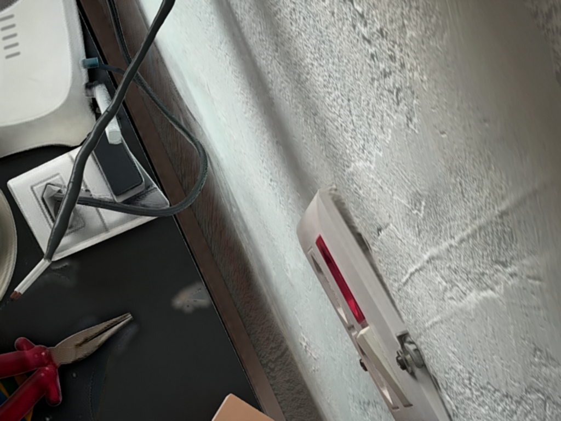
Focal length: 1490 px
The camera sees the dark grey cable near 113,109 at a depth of seventy-three centimetres.
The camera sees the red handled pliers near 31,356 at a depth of one hundred seventeen centimetres.
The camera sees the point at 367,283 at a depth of seventy centimetres.
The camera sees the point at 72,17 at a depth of one hundred twenty-one centimetres.
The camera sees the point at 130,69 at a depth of seventy-four centimetres.
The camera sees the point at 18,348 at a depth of one hundred eighteen centimetres.
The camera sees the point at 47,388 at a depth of one hundred seventeen centimetres.
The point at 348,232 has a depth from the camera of seventy centimetres.
